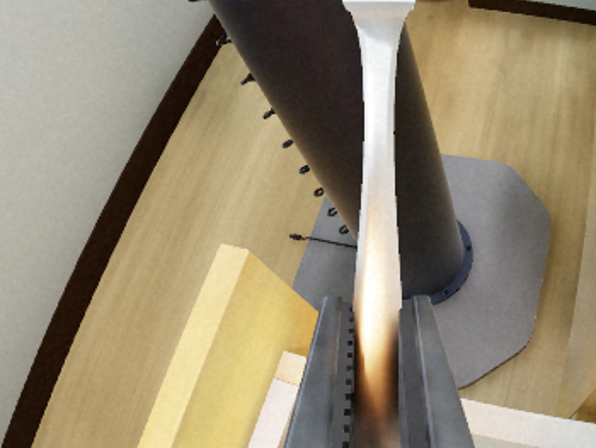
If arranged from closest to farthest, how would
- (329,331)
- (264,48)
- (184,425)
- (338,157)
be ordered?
(329,331)
(184,425)
(264,48)
(338,157)

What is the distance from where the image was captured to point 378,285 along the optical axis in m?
0.126

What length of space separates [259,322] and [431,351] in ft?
0.658

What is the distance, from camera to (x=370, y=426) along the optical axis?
0.410ft

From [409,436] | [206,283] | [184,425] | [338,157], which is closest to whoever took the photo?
[409,436]

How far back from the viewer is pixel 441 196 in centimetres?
79.2

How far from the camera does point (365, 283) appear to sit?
0.127 metres

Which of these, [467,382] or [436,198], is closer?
[436,198]

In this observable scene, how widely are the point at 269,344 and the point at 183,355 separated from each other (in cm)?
6.3

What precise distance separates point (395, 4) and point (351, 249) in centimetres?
100.9

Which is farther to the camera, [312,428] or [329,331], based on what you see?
[329,331]

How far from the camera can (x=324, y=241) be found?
1170 mm

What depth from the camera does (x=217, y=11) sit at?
18.67 inches

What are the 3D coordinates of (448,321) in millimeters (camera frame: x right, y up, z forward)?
(278, -186, 1002)

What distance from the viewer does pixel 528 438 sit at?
0.255 metres

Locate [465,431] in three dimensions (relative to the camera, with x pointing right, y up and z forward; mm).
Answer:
(28, -37, 88)

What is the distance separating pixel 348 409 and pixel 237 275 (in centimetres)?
18.4

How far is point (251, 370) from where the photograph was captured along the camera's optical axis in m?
0.301

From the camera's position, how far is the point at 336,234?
1.173 m

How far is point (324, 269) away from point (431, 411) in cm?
105.4

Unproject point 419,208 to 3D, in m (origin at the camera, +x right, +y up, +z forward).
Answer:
(0.169, 0.020, 0.755)

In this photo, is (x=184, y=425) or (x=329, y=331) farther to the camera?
(x=184, y=425)

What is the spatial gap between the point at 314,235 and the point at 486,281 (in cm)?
38.0
